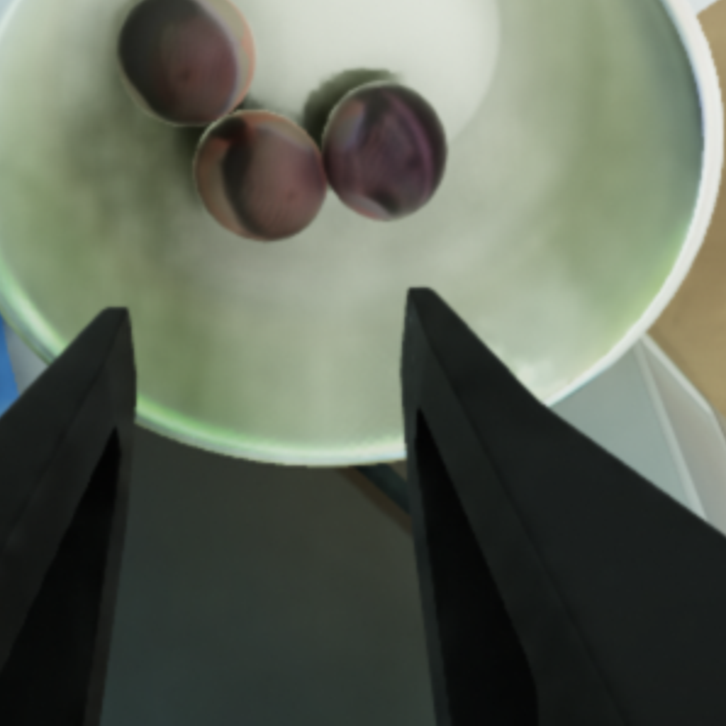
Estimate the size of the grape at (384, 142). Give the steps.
Physical size ~ 2.7 cm
Edges: (384, 80), (384, 221)
Size in the image = 221 - 80 = 141 px
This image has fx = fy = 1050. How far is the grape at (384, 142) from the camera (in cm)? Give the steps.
Distance from the camera = focal length * physical size / size in the image = 1050 * 2.7 / 141 = 20.1 cm
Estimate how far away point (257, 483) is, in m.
0.65
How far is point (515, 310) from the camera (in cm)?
19.9
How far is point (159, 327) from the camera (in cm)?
20.2
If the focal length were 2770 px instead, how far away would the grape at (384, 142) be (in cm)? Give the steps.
Distance from the camera = focal length * physical size / size in the image = 2770 * 2.7 / 141 = 53.0 cm
